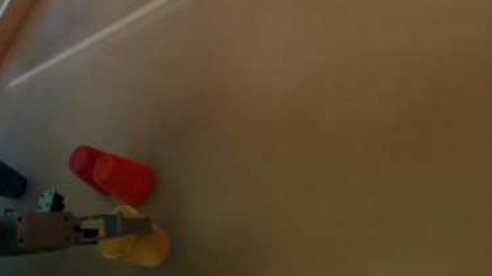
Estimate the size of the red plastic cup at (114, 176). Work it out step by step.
Real size: about 10.3 cm
Opposite edges: (93, 169), (151, 190)
Size in pixels = sqrt((151 - 93)^2 + (190 - 169)^2) = 62 px
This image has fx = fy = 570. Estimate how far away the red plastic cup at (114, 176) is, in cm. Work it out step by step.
Distance from the camera = focal length * real size / size in pixels = 570 * 10.3 / 62 = 94.7 cm
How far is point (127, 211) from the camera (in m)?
0.815
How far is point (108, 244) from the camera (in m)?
0.815
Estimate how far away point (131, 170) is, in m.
0.929
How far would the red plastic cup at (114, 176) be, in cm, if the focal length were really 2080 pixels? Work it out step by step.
Distance from the camera = focal length * real size / size in pixels = 2080 * 10.3 / 62 = 345.5 cm
